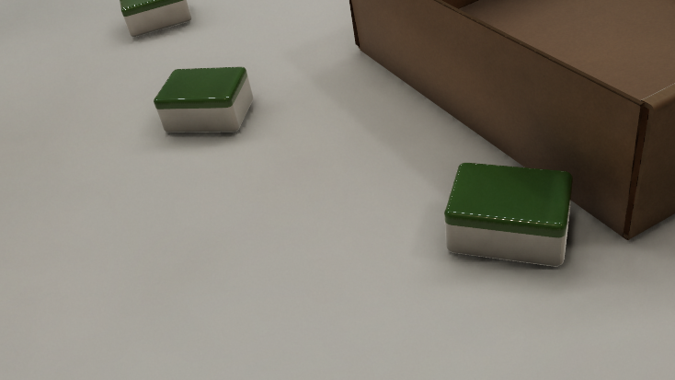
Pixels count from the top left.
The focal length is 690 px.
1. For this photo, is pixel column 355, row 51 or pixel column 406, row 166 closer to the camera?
pixel column 406, row 166
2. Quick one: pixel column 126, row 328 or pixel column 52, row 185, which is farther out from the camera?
pixel column 52, row 185
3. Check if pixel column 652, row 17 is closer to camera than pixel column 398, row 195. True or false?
false
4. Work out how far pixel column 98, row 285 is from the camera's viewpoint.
292 millimeters
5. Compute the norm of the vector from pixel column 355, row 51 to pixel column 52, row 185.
186 millimeters
